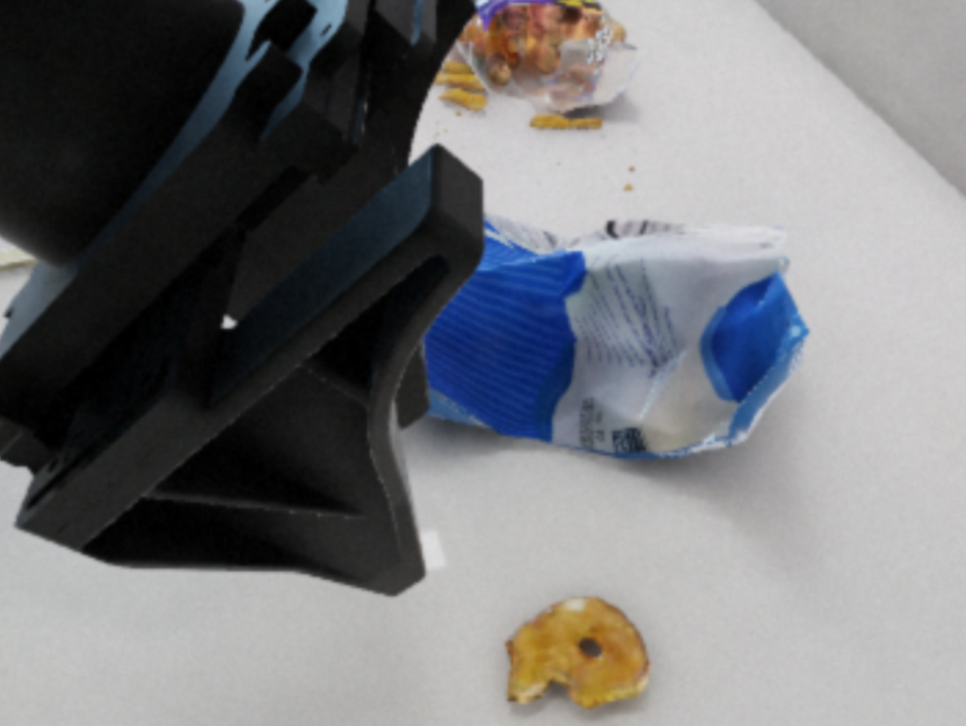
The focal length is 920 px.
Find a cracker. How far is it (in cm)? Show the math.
Position in the image: (542, 636)
Endpoints: (508, 652), (647, 652)
Size in pixels = 647 - 508 = 139 px
Physical size ~ 4.1 cm
Depth = focal length * physical size / size in pixels = 920 * 4.1 / 139 = 27.1 cm
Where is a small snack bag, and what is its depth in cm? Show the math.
Position in the image: (614, 70)
Endpoints: (460, 51), (640, 51)
Size in pixels = 640 - 460 = 180 px
Physical size ~ 10.3 cm
Depth = focal length * physical size / size in pixels = 920 * 10.3 / 180 = 52.6 cm
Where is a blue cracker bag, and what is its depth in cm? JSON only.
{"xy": [716, 310], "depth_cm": 32.4}
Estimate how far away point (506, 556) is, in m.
0.296
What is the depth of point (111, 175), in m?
0.139
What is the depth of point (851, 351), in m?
0.395
